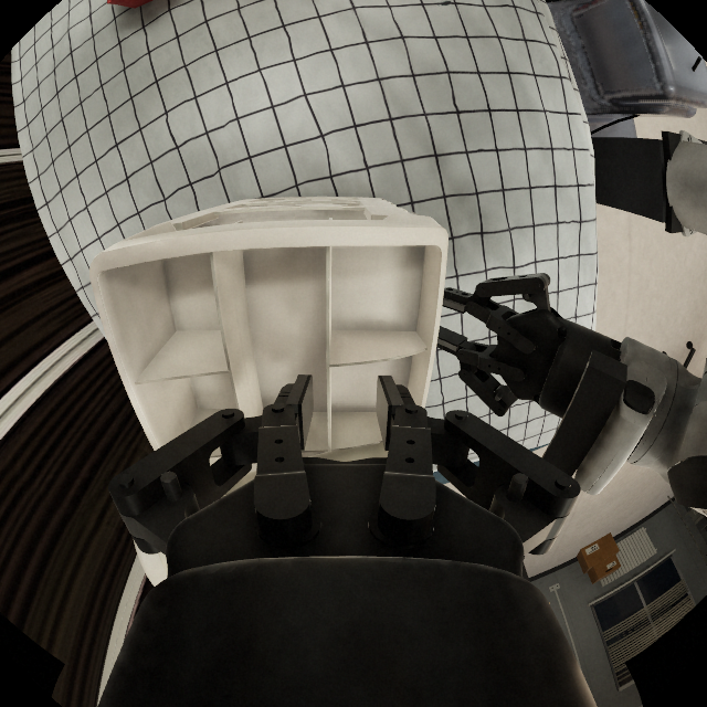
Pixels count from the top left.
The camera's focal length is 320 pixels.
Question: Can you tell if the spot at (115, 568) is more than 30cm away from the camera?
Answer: Yes

